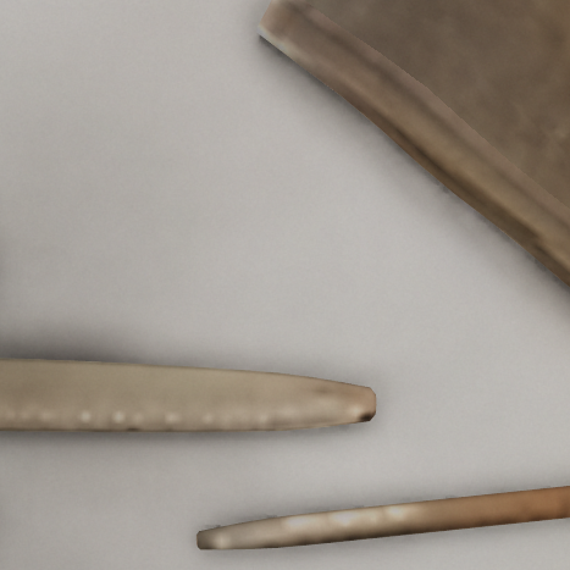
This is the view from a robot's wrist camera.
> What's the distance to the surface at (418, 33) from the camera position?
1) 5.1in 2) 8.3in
2
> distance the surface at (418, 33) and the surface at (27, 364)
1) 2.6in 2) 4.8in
2
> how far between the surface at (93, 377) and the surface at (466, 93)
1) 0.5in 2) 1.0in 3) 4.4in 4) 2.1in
3
